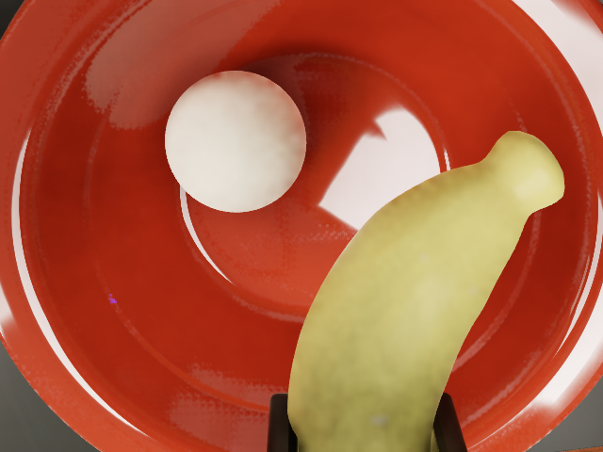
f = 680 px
**How far would I have to move to get from the yellow banana at (390, 395) to the white ball at (229, 125) in a straight line, in mm?**
Roughly 82 millimeters

**I need to know which is nearer the camera, the yellow banana at (390, 395) or the white ball at (229, 125).**
The yellow banana

**Is the spot at (476, 226) at less than 64 millimeters from the camera? Answer yes or no.**
No

**Could you estimate how far the spot at (122, 288) is from the camera, in mm?**
Roughly 205 millimeters

**Now find how far the spot at (475, 191) is from the spot at (405, 217). (in mm)**
Roughly 13 millimeters

